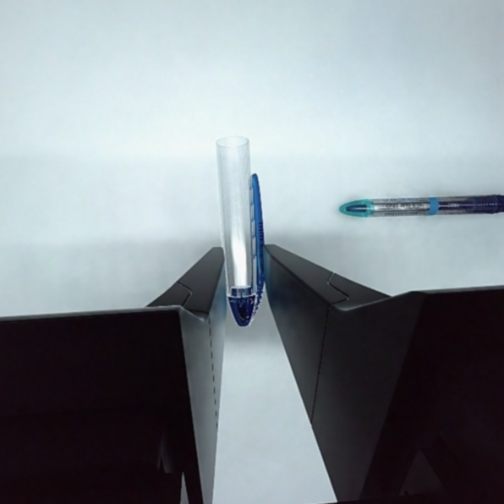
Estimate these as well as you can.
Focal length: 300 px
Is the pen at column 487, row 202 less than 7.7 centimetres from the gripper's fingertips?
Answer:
No
